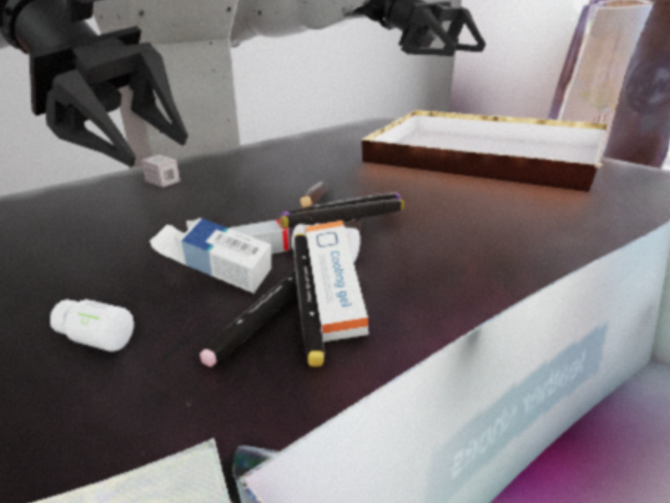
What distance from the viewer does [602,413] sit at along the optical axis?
0.922 feet

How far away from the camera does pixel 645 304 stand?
29.9 cm

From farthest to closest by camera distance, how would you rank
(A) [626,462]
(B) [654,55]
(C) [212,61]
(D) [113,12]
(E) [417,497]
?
(B) [654,55]
(C) [212,61]
(D) [113,12]
(A) [626,462]
(E) [417,497]

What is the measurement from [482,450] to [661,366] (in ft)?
0.59

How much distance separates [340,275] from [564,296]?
17.1 centimetres

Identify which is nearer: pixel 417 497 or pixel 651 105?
pixel 417 497

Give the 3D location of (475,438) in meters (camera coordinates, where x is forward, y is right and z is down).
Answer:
(0.209, 0.063, 0.085)

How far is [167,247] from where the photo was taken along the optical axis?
0.43 meters

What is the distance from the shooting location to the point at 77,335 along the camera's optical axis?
0.32 metres

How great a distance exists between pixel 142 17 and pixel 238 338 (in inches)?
23.78

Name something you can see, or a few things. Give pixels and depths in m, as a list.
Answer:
- black marker [314, 357]: 0.314 m
- white pill bottle [92, 324]: 0.318 m
- gold rimmed tray [454, 147]: 0.816 m

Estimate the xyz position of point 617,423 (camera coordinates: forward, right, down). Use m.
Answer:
(0.273, 0.160, 0.099)

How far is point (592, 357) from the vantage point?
0.889 feet

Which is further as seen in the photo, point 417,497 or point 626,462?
point 626,462

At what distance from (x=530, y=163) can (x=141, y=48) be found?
492mm

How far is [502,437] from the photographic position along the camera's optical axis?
0.23 metres

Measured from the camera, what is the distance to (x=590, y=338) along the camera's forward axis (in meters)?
0.27

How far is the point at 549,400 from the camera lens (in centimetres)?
25.0
